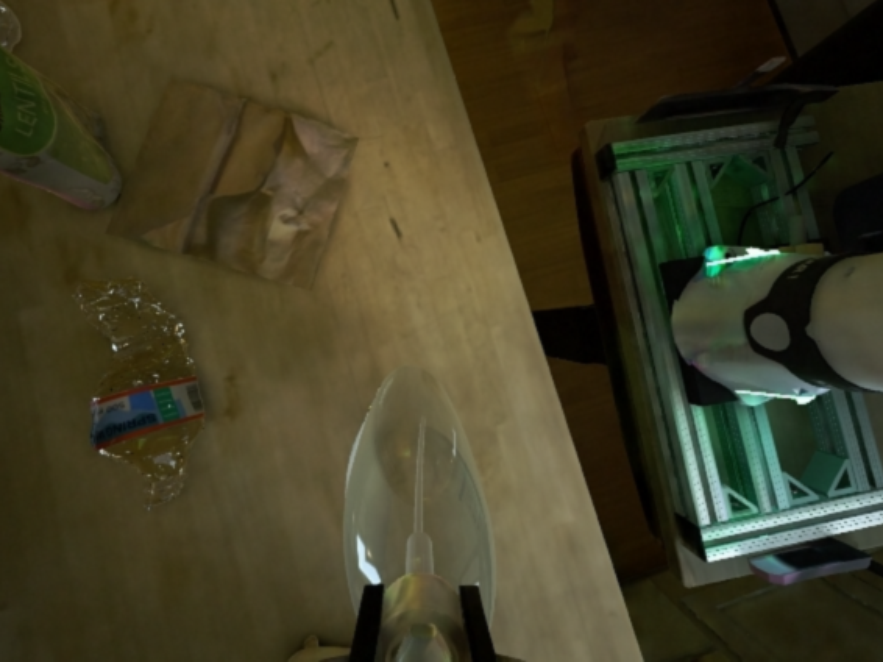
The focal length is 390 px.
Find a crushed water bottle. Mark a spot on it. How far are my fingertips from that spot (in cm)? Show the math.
Where the fingertips would meet: pixel (421, 615), depth ~ 13.2 cm
Crushed water bottle: pixel (141, 422), depth ~ 31.0 cm
Ahead = object depth - fingertip depth = 31.0 - 13.2 = 17.8 cm
Right of the fingertips ~ -21.9 cm
Down from the fingertips ~ -0.4 cm
Distance = sqrt(ahead**2 + right**2 + down**2) = sqrt(17.8**2 + (-21.9)**2 + (-0.4)**2) = 28.2 cm
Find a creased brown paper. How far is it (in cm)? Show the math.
Position in the image: (244, 152)
Edge pixels: (137, 154), (334, 213)
Apparent size = sqrt((334 - 137)**2 + (213 - 154)**2) = 206 px
Physical size ~ 20.1 cm
Distance from the camera = focal length * physical size / apparent size = 390 * 20.1 / 206 = 38.1 cm
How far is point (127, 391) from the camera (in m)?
0.309
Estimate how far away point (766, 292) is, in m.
0.360
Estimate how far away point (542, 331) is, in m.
0.862
